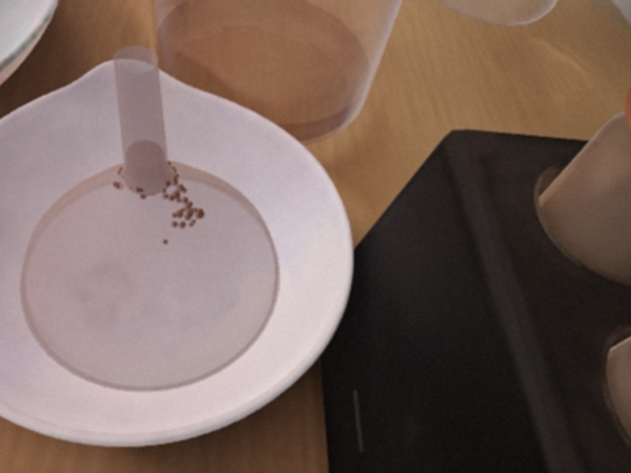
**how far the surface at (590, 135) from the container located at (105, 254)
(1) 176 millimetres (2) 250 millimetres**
2

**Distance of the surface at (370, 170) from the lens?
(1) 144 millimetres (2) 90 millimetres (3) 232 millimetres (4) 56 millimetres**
3

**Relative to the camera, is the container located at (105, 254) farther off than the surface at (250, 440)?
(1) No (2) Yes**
1

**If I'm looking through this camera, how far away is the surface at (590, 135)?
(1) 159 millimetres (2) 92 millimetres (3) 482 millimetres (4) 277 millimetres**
4

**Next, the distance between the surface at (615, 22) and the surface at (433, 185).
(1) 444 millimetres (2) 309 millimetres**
2

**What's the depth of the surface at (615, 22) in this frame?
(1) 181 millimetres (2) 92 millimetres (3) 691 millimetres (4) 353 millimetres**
4

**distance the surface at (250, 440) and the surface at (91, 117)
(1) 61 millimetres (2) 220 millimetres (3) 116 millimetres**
3

